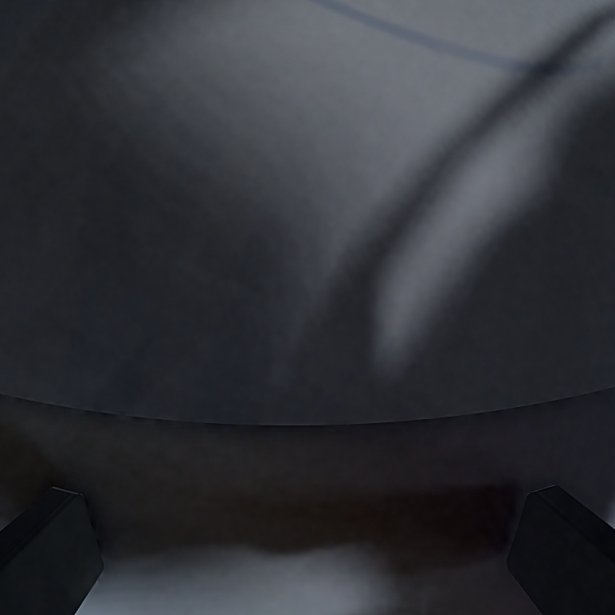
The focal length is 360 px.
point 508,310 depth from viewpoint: 5cm
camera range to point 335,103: 5cm
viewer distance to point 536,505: 5cm
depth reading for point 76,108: 5cm
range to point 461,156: 5cm
